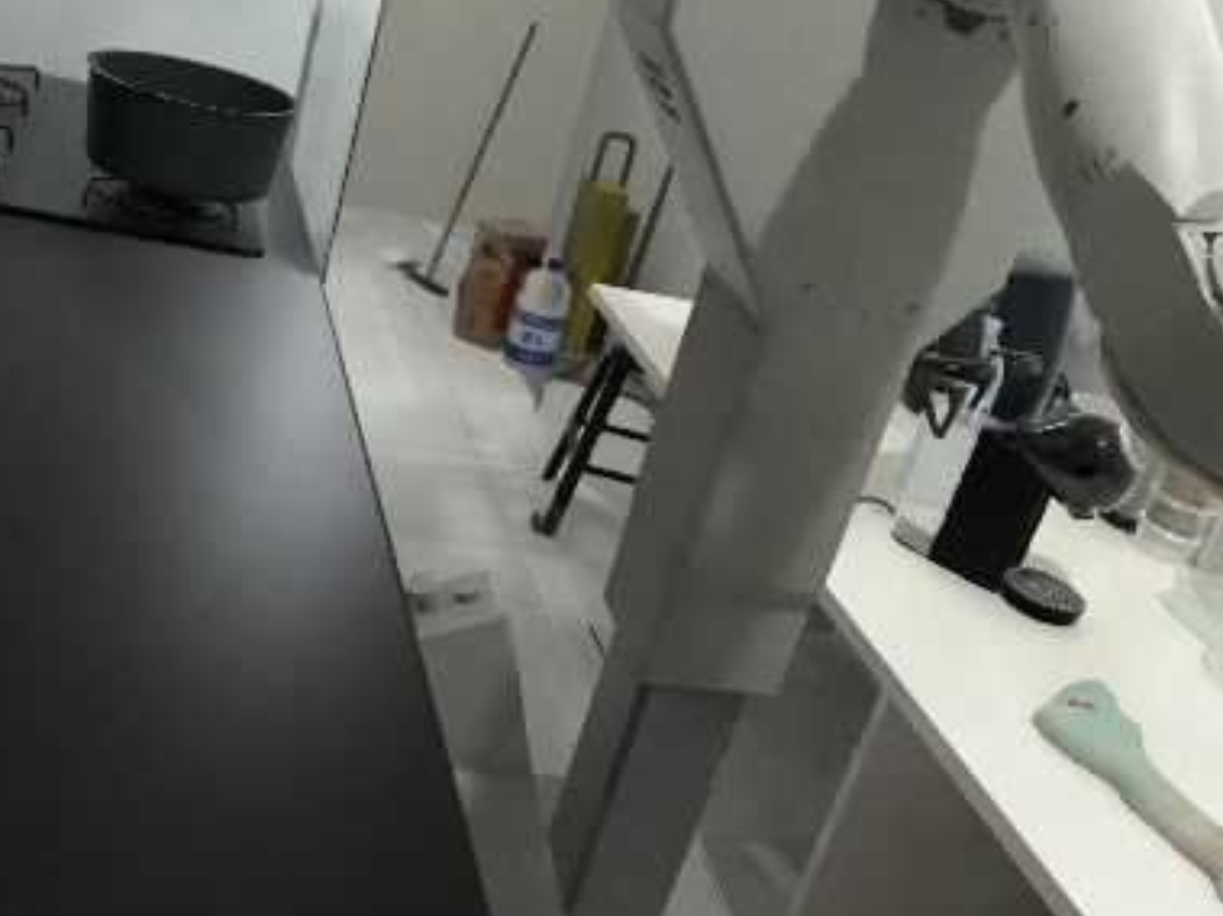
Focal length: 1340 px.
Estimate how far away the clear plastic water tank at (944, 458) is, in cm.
176.8
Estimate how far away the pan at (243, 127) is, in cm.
129.4
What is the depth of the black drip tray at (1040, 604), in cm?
157.4
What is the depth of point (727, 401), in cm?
122.4
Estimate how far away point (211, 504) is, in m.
0.898
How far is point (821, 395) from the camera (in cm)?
121.6
